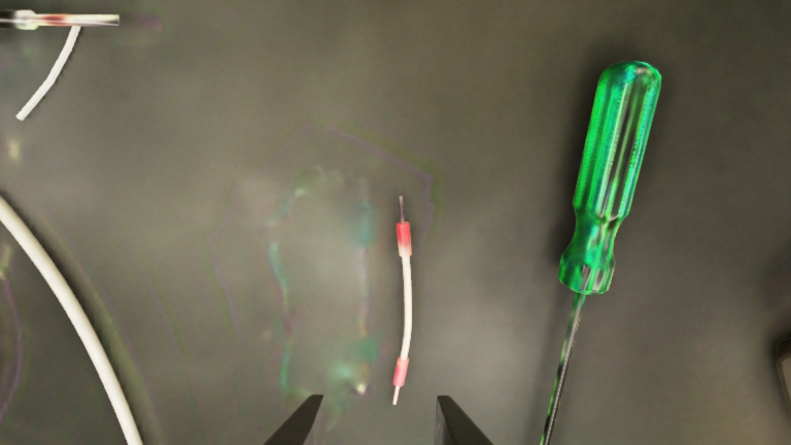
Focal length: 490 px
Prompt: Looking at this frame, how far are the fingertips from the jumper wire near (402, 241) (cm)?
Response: 5.7

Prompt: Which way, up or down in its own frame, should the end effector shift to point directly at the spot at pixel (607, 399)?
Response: down

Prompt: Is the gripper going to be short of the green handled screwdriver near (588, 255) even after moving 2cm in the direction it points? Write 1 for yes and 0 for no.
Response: 1

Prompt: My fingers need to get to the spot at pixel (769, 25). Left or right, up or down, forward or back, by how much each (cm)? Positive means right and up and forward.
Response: (+10.8, +8.4, +5.6)

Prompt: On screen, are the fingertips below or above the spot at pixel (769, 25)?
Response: below

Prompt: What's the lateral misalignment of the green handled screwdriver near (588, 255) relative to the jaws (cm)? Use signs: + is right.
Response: +6.0

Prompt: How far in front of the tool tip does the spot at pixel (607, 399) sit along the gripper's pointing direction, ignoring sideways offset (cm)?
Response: 5.5

